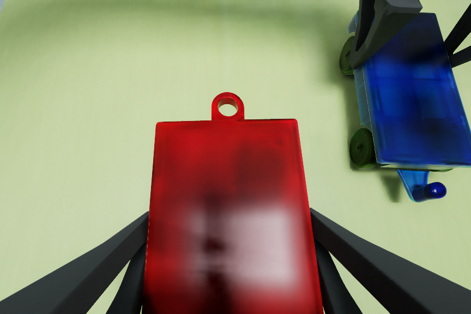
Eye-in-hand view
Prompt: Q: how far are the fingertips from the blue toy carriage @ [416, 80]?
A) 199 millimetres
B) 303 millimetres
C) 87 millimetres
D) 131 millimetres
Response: A

